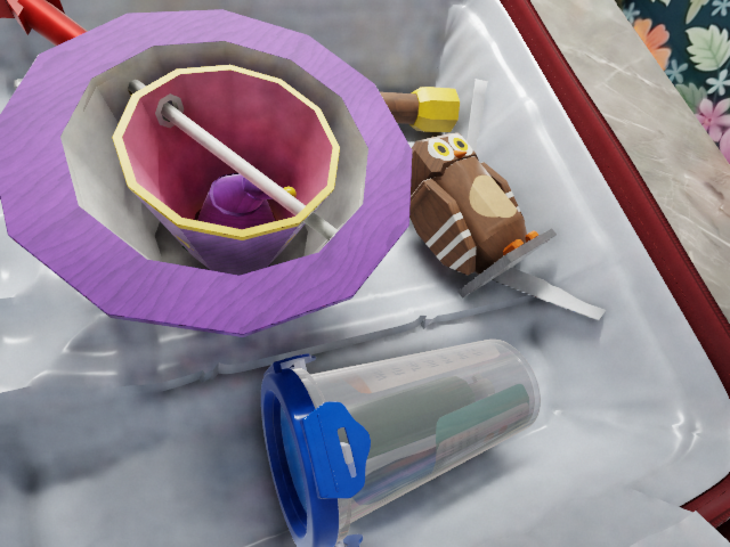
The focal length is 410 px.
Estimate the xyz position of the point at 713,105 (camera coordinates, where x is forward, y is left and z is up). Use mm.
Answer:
(584, -499, 241)

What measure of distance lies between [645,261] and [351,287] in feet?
0.69

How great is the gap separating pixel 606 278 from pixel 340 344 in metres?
0.18

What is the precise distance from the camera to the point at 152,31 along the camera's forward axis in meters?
0.19

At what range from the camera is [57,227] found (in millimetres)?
145

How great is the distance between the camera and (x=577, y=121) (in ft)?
0.97

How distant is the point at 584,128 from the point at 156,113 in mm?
275

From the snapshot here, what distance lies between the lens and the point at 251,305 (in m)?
0.15

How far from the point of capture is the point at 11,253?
21.7 cm

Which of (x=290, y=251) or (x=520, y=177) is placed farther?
(x=520, y=177)

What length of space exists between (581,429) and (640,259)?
0.12m

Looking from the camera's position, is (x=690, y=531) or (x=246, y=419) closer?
(x=690, y=531)

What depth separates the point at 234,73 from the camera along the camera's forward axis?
0.20 m

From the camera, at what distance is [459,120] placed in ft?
1.21

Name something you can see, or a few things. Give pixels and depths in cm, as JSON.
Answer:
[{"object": "long thin rod", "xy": [201, 136], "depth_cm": 18.7}, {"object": "brown rod", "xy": [421, 107], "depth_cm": 34.5}, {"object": "owl", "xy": [440, 212], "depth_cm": 27.1}]

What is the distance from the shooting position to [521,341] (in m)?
0.31

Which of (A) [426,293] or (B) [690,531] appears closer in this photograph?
(B) [690,531]

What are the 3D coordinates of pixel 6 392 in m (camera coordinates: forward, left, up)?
(0.179, 0.157, -0.052)
